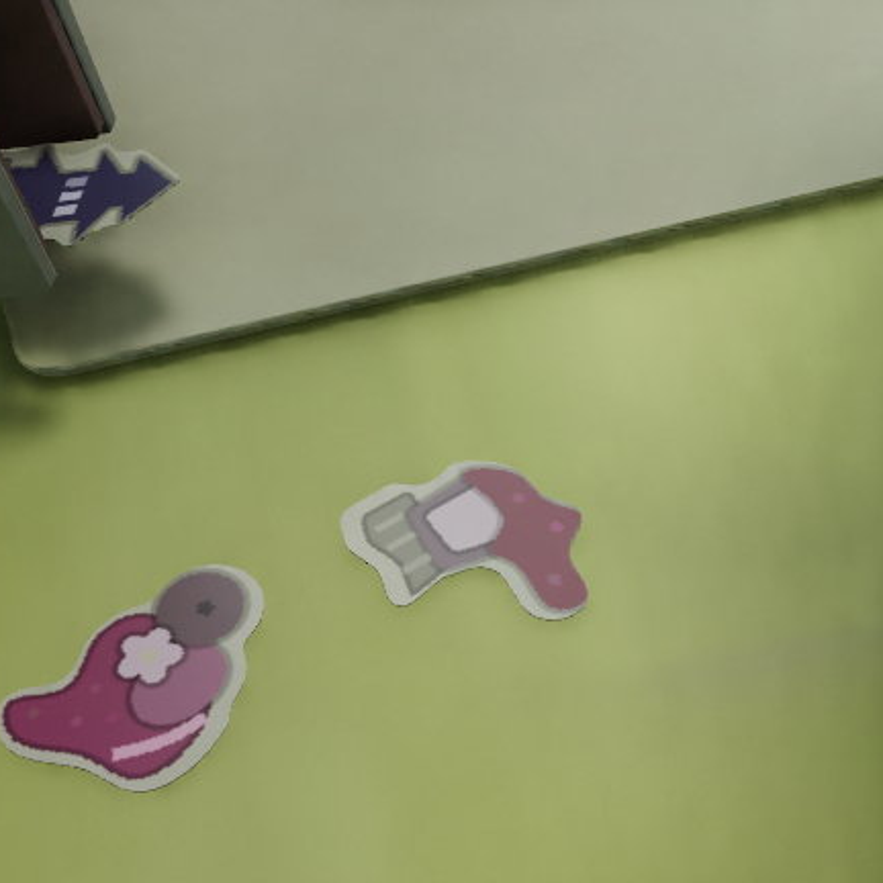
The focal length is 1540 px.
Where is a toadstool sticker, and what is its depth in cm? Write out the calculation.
Location: (381, 528)
Edges: (341, 524), (569, 546)
Size in the image = sqrt((569 - 341)^2 + (546 - 524)^2) = 229 px
True size: about 3.0 cm
Distance = focal length * true size / size in the image = 1540 * 3.0 / 229 = 20.2 cm
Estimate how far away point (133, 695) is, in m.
0.183
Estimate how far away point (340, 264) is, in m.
0.235
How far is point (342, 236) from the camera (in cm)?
23.9
